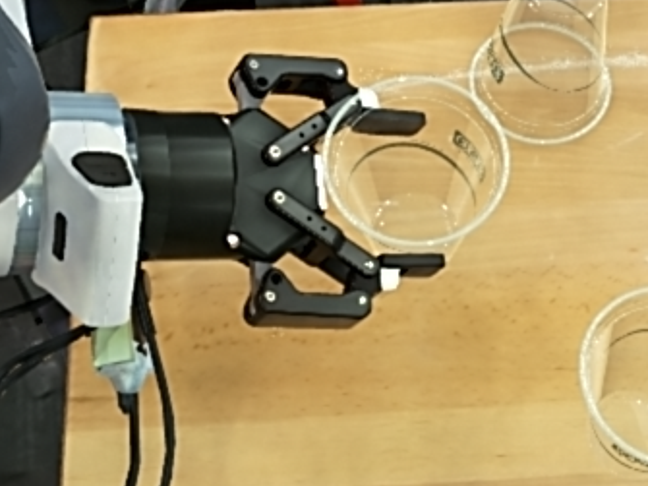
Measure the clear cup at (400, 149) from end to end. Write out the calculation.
True span ~ 9.4 cm
Endpoints: (350, 99), (476, 226)
Apparent span = sqrt((476 - 350)**2 + (226 - 99)**2) = 179 px
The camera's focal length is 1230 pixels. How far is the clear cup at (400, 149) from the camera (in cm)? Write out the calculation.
Distance from the camera = focal length * true span / apparent span = 1230 * 9.4 / 179 = 64.6 cm
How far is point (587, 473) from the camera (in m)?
0.694
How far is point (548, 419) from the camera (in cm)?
70.9
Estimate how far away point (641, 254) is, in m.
0.763
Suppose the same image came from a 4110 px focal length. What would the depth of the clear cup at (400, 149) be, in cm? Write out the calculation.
Distance from the camera = focal length * true span / apparent span = 4110 * 9.4 / 179 = 215.8 cm
